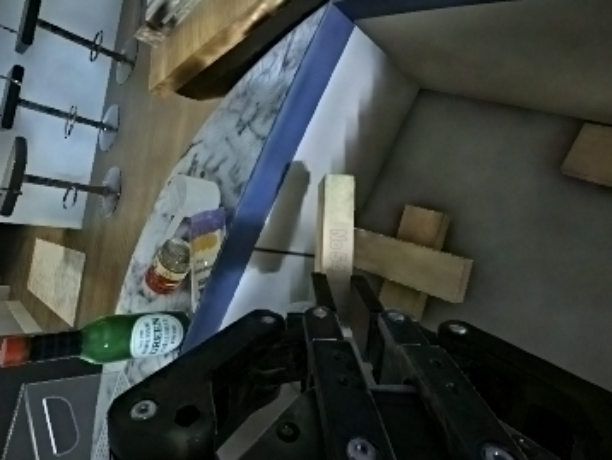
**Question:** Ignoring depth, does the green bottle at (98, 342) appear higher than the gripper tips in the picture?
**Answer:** No.

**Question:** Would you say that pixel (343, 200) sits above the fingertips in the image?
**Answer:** Yes.

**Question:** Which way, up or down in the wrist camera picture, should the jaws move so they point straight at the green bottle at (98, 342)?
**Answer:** Down.

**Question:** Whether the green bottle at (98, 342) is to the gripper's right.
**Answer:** No.

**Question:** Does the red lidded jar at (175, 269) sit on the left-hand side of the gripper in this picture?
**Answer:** Yes.

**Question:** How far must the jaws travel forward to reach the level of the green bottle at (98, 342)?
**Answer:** 6.1in.

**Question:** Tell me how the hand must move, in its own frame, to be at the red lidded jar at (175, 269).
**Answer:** Left by 5.8in, down by 3.1in, forward by 8.9in.

